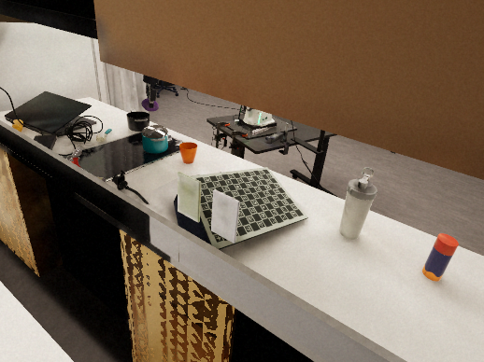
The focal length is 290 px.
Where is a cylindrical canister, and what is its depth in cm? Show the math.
Position in the image: (443, 251)
Edges: (428, 278), (450, 236)
Size in the image = sqrt((450 - 428)^2 + (278 - 236)^2) = 47 px
Actual size: about 14.2 cm
Depth = focal length * actual size / size in the image = 290 * 14.2 / 47 = 87.6 cm
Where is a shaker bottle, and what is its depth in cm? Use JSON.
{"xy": [363, 196], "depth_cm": 89.2}
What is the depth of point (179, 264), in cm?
80.8
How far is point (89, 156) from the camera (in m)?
1.25
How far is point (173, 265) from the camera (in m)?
0.83
